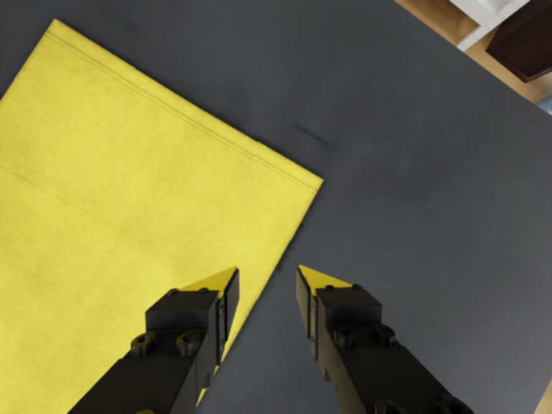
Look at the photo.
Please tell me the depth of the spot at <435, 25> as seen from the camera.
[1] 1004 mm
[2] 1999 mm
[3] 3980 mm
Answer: [1]
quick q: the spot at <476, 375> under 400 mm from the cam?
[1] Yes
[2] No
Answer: [1]
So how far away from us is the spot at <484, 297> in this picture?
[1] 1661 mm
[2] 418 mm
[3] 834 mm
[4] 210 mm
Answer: [4]
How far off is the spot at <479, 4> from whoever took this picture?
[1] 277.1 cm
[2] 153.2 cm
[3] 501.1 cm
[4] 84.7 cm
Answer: [4]
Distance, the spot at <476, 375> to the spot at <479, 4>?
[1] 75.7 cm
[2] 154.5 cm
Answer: [2]
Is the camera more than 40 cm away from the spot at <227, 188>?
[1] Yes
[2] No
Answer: [2]
